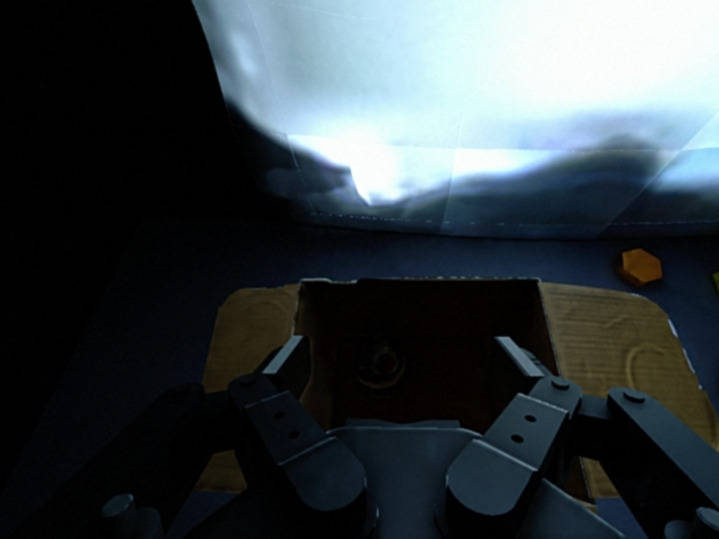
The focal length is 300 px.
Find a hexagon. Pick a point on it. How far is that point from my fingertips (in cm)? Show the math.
Where the fingertips would meet: at (399, 351), depth: about 15.0 cm
Hexagon: at (627, 268), depth: about 39.8 cm
Forward = object depth - fingertip depth = 39.8 - 15.0 = 24.8 cm
Right of the fingertips: about 31.1 cm
Down from the fingertips: about -4.1 cm
Distance = sqrt(forward^2 + right^2 + down^2) = sqrt(24.8^2 + 31.1^2 + (-4.1)^2) = 40.0 cm
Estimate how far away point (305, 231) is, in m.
0.46
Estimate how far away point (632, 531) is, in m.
0.29
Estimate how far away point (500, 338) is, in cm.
13.6
